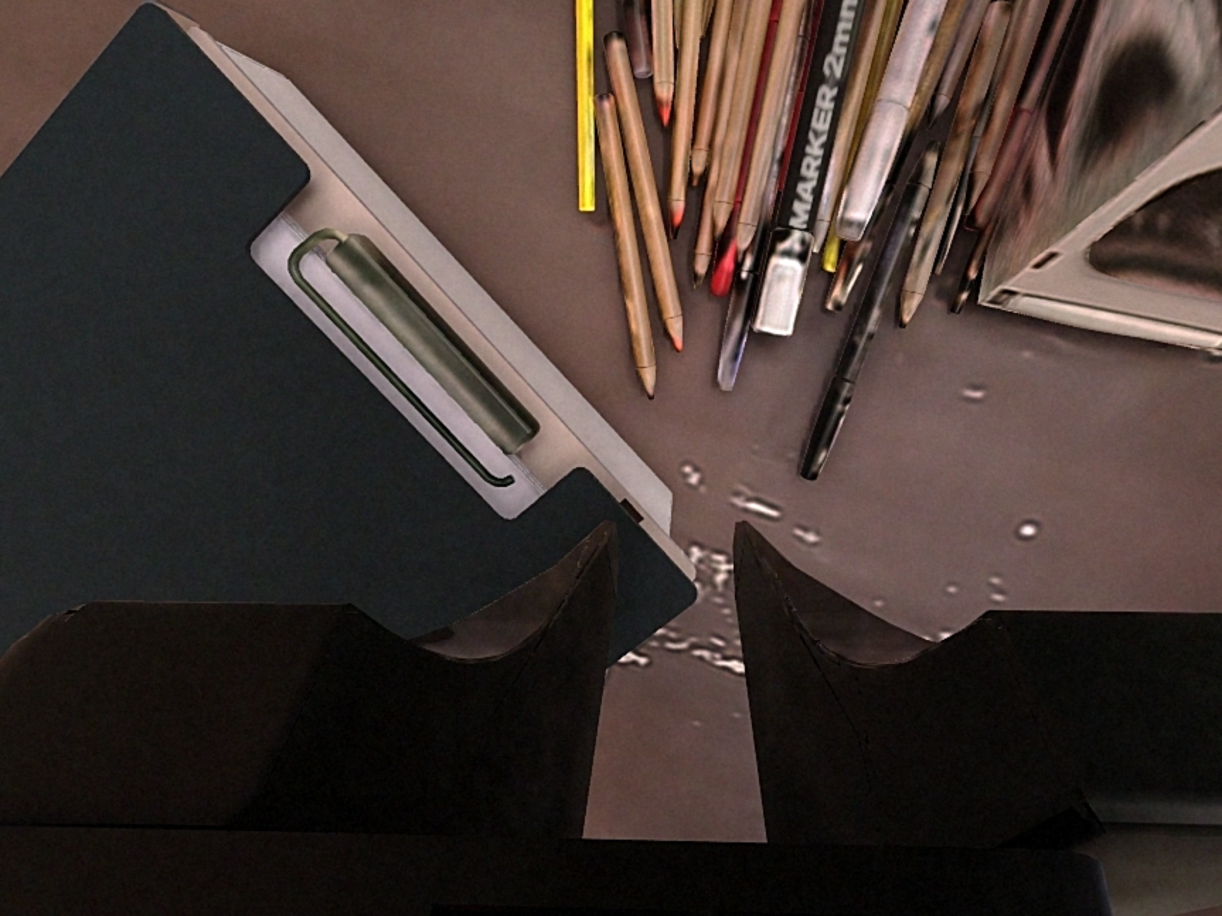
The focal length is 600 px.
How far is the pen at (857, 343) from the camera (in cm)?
24.0
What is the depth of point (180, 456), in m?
0.193
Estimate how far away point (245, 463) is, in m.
0.193
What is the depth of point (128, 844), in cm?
2.6
